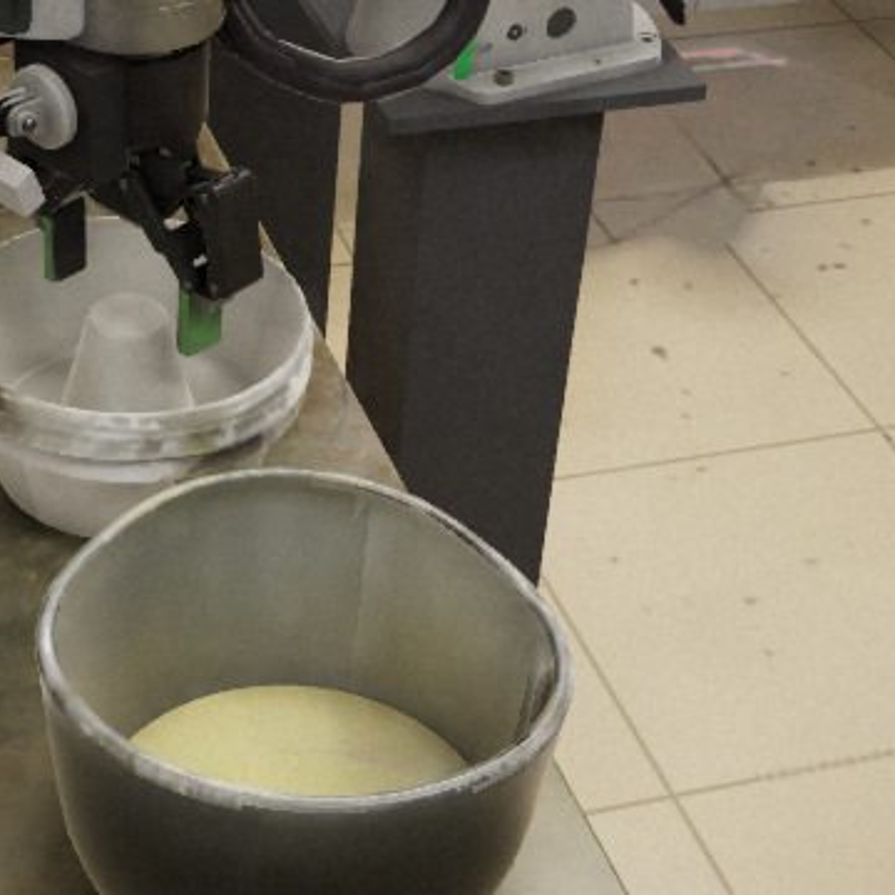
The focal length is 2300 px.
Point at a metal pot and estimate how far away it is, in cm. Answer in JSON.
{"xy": [331, 682], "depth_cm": 108.8}
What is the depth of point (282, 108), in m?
2.24
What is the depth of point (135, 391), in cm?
117.6
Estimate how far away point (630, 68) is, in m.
1.61
